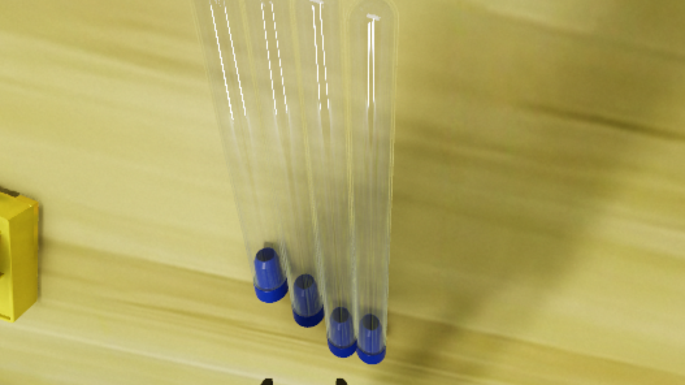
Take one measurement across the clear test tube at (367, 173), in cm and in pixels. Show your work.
Real size ~ 1.5 cm
Endpoints: (349, 173), (392, 173)
Size in the image = 392 - 349 = 43 px
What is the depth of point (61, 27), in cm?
9.9
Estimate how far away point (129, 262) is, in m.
0.148
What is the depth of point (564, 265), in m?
0.126
